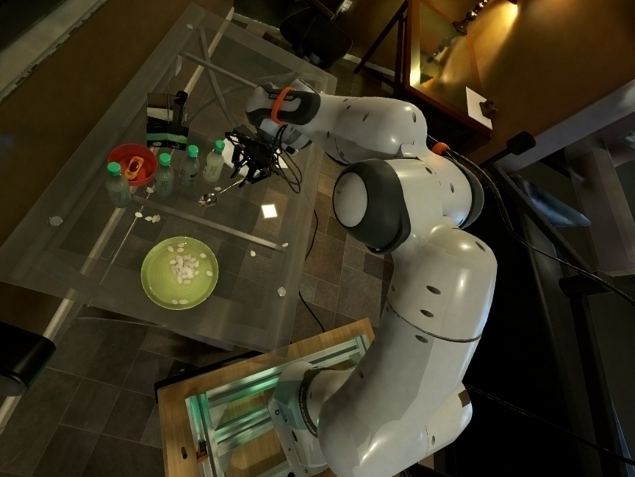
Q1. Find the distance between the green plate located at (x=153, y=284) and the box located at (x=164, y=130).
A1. 16.6 inches.

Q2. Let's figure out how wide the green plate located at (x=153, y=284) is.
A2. 7.3 inches.

